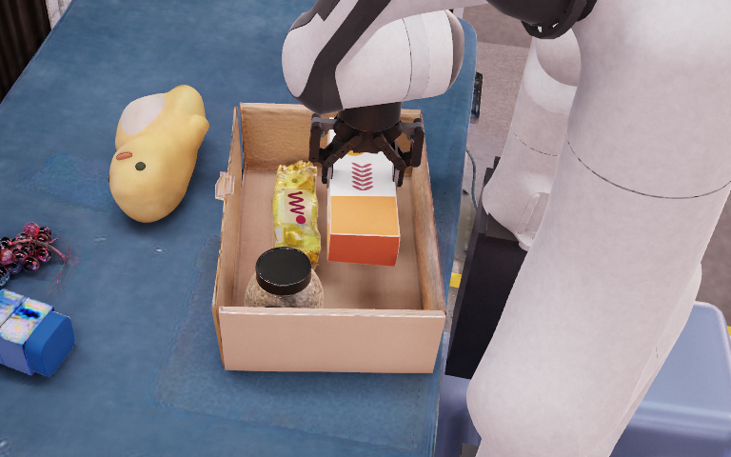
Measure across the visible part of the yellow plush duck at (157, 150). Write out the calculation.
Physical size ≈ 11.3 cm
Edges: (116, 136), (195, 164)
Size in pixels = sqrt((195 - 116)^2 + (164 - 136)^2) = 84 px
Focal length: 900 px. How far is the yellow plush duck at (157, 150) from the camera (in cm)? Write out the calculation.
Depth = focal length * physical size / size in pixels = 900 * 11.3 / 84 = 121.1 cm
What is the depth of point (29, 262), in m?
1.14
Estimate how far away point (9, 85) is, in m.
1.86
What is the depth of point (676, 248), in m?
0.57
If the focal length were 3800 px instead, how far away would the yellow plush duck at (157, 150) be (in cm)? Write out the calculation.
Depth = focal length * physical size / size in pixels = 3800 * 11.3 / 84 = 511.2 cm
